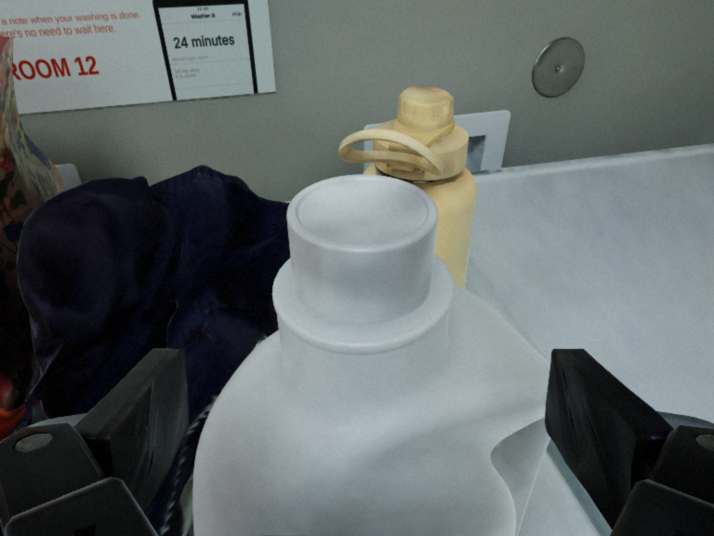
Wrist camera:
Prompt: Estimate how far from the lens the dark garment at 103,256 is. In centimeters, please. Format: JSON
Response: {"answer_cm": 34.5}

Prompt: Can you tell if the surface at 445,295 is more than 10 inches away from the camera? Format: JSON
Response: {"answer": false}

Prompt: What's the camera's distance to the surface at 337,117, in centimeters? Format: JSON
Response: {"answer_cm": 86.2}

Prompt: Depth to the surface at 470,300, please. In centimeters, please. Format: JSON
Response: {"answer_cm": 22.7}

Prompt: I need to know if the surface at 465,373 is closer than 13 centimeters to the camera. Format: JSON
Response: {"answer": false}

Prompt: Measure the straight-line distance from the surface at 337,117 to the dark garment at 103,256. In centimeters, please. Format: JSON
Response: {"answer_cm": 58.9}

